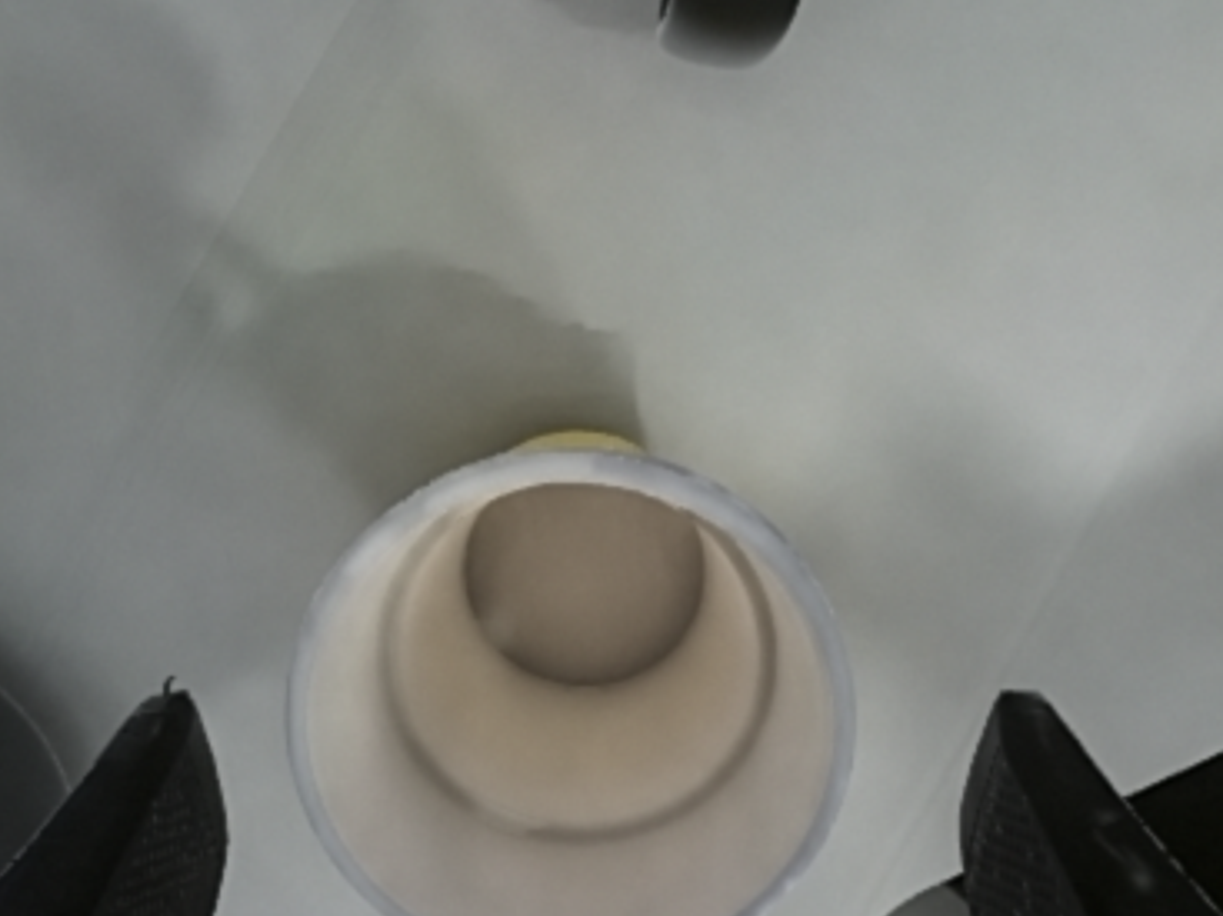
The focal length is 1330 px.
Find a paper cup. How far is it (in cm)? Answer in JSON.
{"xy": [578, 617], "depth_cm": 24.8}
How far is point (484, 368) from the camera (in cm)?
24.3
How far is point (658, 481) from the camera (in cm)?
16.0
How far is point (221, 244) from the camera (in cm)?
23.6
